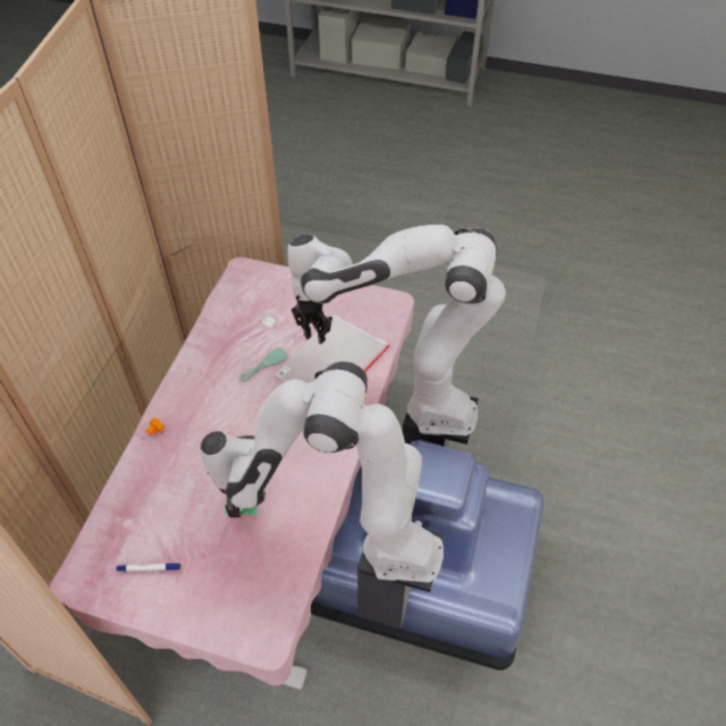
The spot at pixel (140, 1) appears at a camera distance of 7.7 ft.
Looking through the camera, the spot at pixel (455, 528) is about 7.5 ft away.
Seen from the camera, the spot at pixel (403, 258) lies at a depth of 6.3 ft.
Between the spot at pixel (245, 149) and the spot at pixel (371, 526), the one lying at greater depth is the spot at pixel (245, 149).
The straight-line distance between the spot at pixel (455, 528) and the spot at pixel (183, 50) is 5.8 ft.
Relative to the camera, the spot at pixel (183, 50) sits at a depth of 8.2 ft.
